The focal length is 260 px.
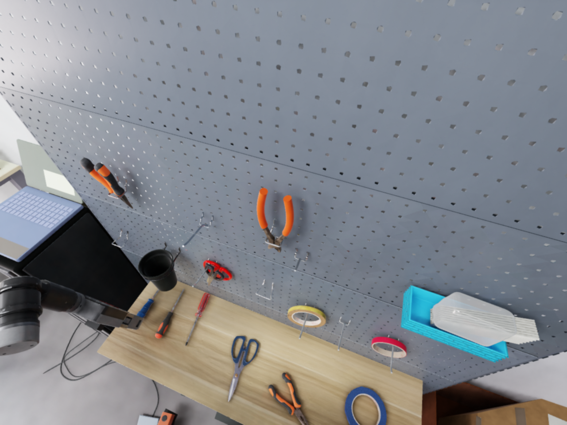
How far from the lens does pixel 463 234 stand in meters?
0.37

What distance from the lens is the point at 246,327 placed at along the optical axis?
90.8 cm

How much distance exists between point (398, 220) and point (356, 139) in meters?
0.15

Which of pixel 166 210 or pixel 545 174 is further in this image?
pixel 166 210

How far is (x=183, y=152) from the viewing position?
1.543 feet

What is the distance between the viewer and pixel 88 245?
1008mm

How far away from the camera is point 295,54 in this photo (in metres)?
0.29

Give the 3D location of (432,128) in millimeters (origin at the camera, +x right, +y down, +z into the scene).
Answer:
(163, -93, 289)

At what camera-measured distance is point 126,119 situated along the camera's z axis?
0.46 meters

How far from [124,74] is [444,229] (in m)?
0.52

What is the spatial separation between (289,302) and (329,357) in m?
0.26

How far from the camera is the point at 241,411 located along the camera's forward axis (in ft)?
2.49

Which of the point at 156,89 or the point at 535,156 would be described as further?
the point at 156,89

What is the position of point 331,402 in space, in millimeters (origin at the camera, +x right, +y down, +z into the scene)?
(142, 561, 780)

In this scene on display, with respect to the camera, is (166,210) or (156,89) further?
(166,210)

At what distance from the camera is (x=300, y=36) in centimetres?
27.2

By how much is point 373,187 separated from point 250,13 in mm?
257
